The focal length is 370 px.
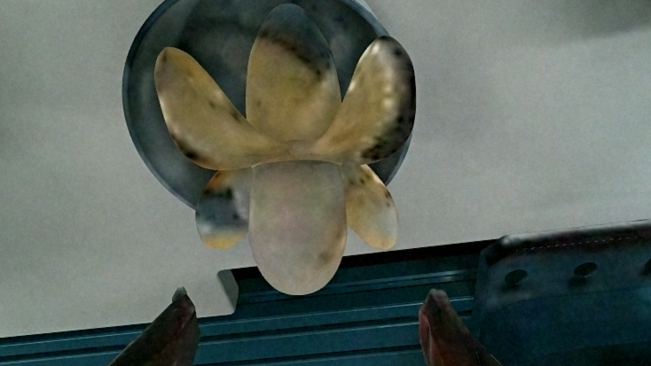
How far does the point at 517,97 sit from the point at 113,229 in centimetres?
26.1

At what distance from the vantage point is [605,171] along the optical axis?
0.23 meters

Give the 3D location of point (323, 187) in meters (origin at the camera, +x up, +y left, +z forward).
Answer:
(-0.002, 0.001, 0.135)

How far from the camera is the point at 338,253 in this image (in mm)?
139

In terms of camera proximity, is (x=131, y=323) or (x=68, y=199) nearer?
(x=68, y=199)

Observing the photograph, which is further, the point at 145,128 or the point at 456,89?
the point at 456,89

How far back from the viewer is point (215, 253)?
0.26 m

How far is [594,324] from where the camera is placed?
0.26m

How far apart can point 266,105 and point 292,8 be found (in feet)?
0.15

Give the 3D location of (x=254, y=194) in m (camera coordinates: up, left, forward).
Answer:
(-0.004, 0.027, 0.138)

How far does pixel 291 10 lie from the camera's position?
0.493 ft

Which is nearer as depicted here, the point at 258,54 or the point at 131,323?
the point at 258,54

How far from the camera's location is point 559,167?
22.4 centimetres

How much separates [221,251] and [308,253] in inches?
5.92

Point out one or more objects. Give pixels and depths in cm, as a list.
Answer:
- banana (269,164): 13.6 cm

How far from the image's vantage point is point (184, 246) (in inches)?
10.20

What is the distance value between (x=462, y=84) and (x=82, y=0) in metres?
0.18

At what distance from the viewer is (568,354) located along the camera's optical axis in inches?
8.34
